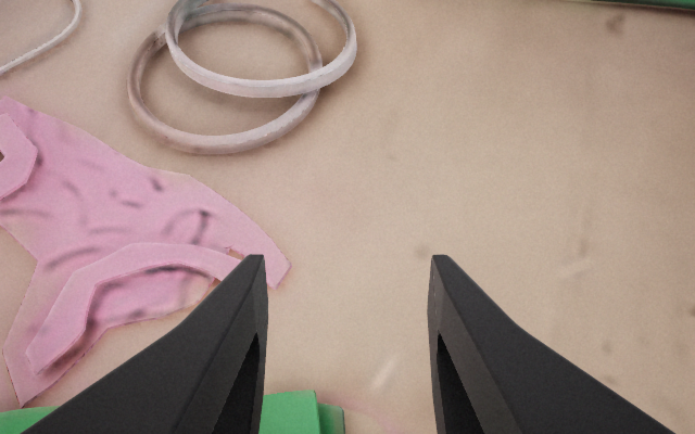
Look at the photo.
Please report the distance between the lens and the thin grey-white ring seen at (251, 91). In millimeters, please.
Roughly 293 mm from the viewpoint.
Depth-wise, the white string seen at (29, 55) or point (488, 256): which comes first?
Point (488, 256) is closest.
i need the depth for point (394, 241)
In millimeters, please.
I'd say 263 mm.
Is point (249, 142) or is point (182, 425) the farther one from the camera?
Looks like point (249, 142).
